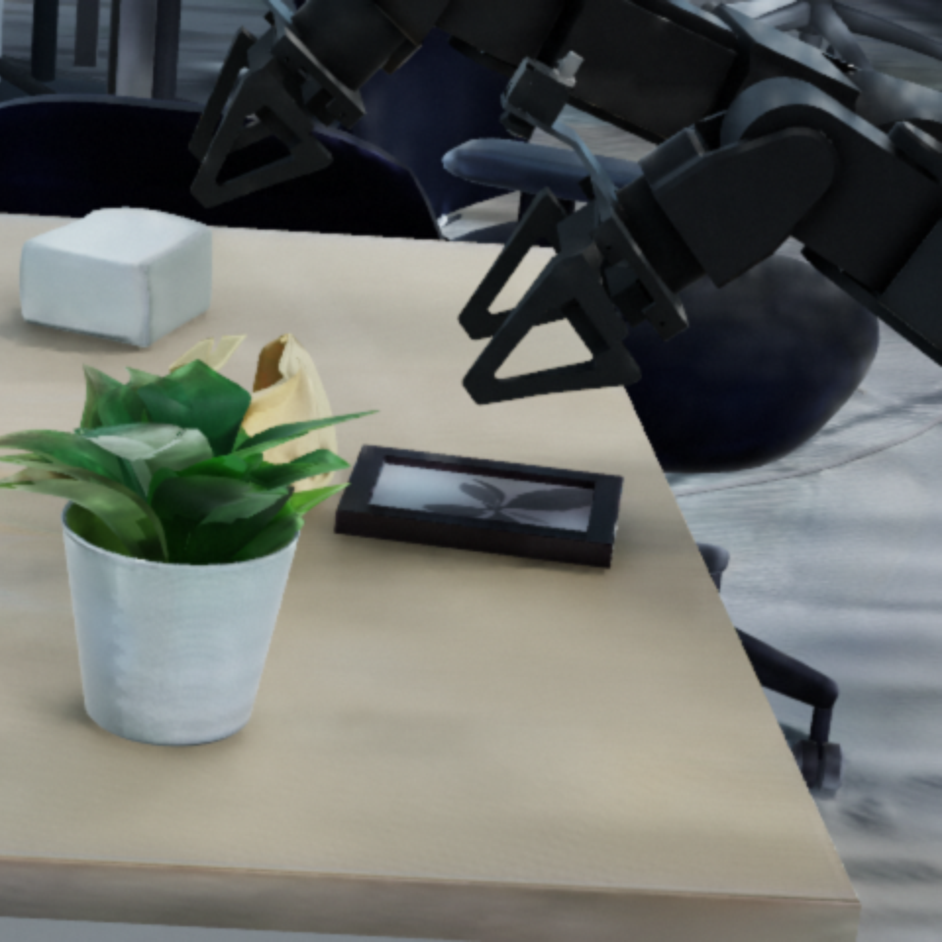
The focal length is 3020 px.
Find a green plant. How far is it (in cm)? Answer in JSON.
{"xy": [197, 552], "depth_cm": 140.0}
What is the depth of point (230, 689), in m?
1.398
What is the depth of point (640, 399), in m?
2.884
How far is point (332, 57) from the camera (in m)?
1.711
